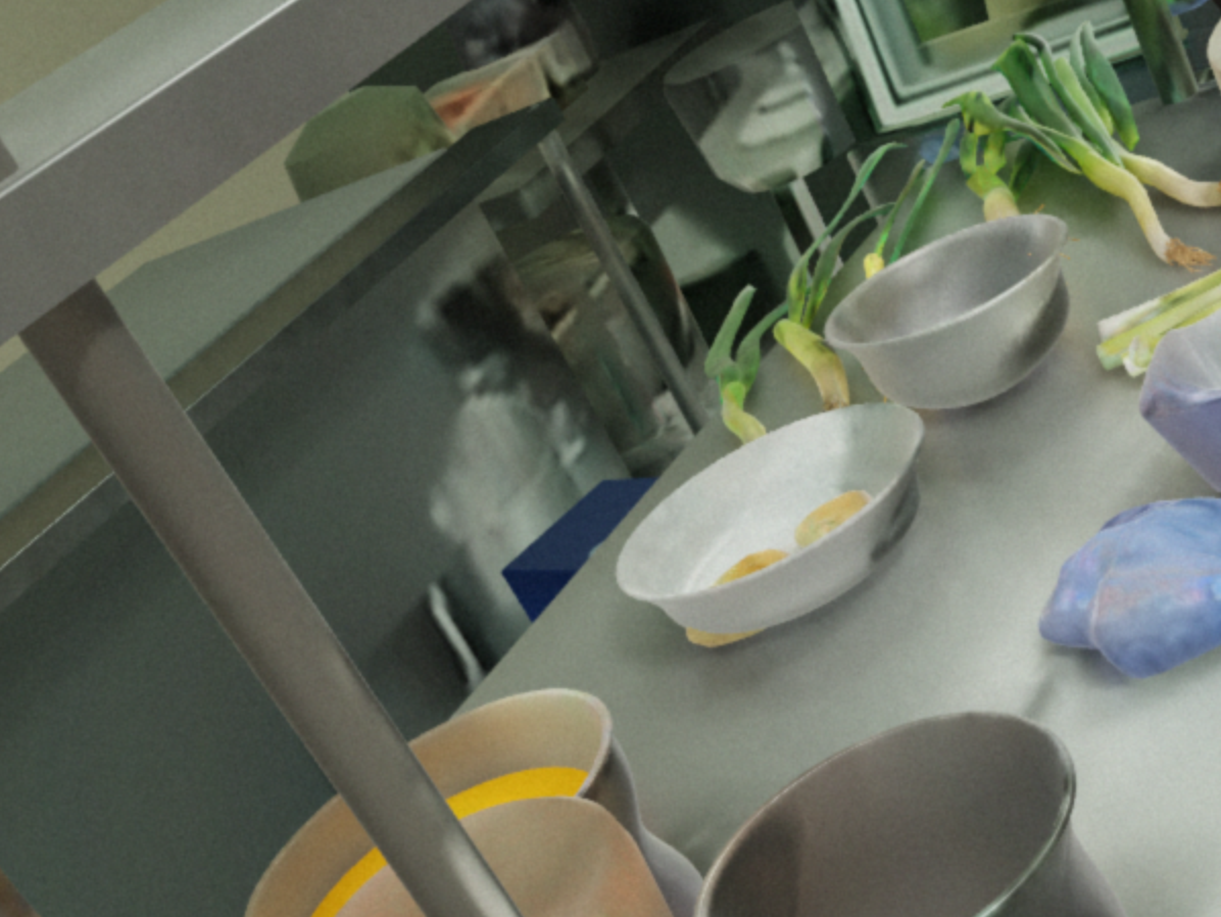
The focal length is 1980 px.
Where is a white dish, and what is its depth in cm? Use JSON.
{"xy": [750, 493], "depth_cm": 131.0}
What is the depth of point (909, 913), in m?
0.838
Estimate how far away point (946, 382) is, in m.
1.289
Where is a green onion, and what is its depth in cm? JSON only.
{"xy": [974, 105], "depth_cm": 172.1}
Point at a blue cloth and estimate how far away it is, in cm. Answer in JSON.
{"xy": [1148, 607], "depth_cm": 93.6}
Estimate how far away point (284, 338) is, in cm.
261.9
